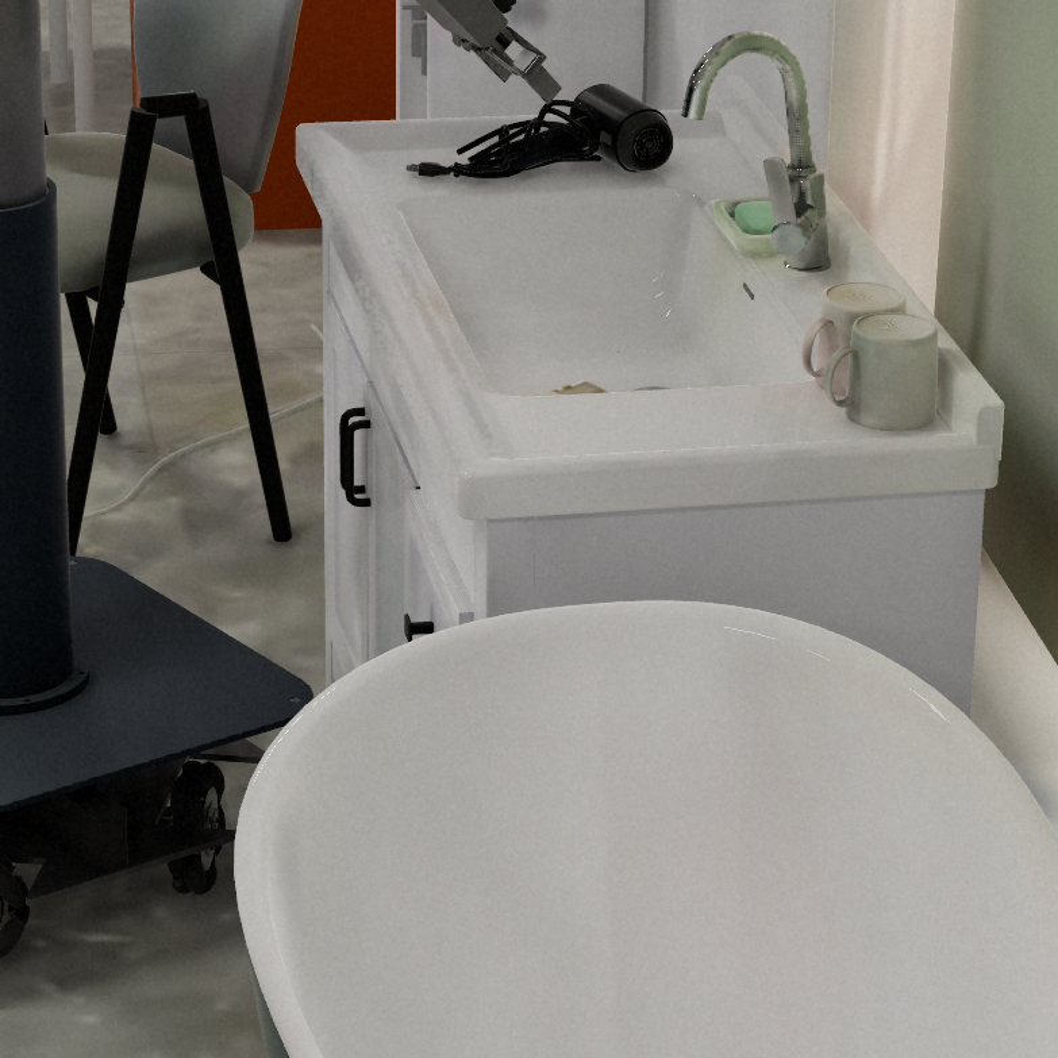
Query: Planning a pinch grasp on the grey-green mug at (885,384): how wide is it? Report lengths in metres. Just the number.
Result: 0.11
Query: For the chrome sink tap at (791,238) and the grey armchair, which is farther from the camera?
Result: grey armchair
